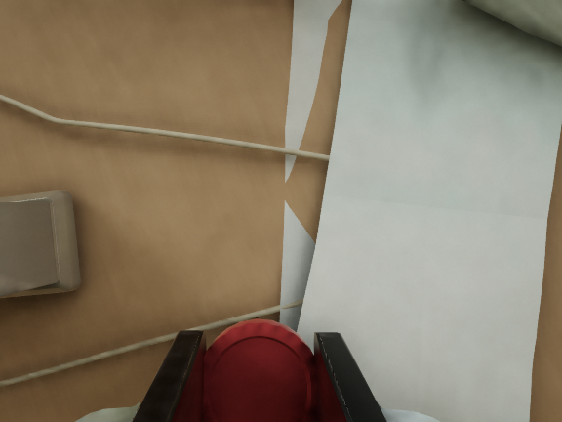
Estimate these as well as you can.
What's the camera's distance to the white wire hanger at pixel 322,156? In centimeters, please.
11.9cm
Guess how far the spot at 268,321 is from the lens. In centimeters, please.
8.7cm
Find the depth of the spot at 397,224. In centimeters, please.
11.5cm
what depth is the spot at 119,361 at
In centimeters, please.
12.6cm
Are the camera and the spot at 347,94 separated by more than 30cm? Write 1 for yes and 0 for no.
0
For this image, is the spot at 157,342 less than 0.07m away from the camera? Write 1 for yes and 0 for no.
0
